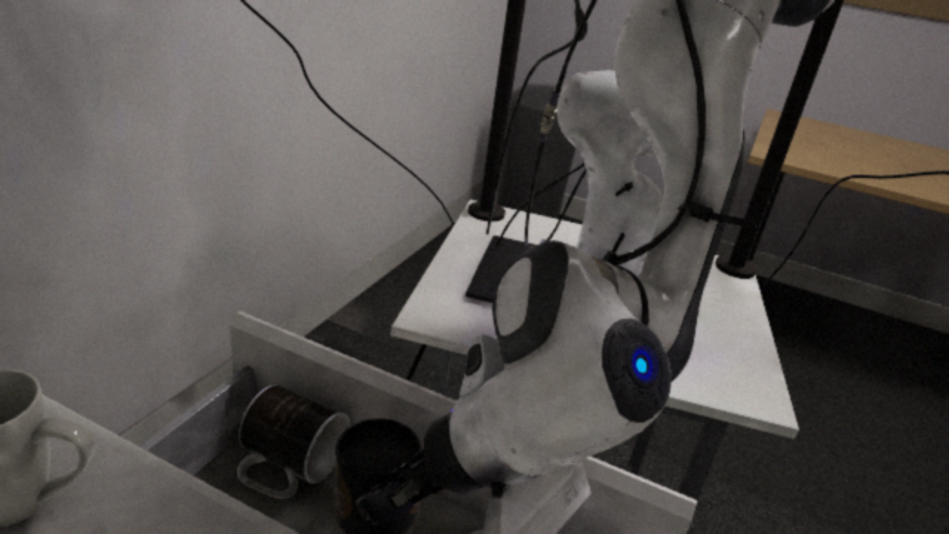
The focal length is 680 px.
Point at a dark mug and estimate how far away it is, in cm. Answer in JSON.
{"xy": [273, 414], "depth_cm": 79.7}
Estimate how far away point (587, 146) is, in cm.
93.9
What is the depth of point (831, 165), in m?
2.122
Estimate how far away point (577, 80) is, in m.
0.919
